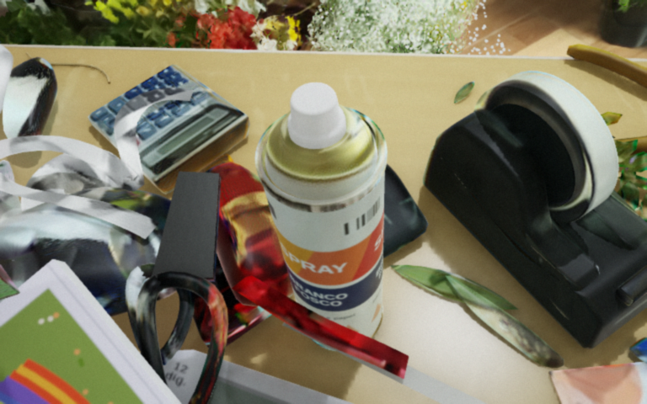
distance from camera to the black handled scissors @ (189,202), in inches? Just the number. 14.3
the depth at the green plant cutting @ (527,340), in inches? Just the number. 14.2
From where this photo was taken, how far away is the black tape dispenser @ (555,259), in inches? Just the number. 13.5
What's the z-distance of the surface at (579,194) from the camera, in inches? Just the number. 12.7
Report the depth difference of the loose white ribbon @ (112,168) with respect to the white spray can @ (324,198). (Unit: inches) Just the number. 7.5
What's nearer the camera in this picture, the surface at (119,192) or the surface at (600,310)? surface at (600,310)
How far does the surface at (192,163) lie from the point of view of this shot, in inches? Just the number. 18.1
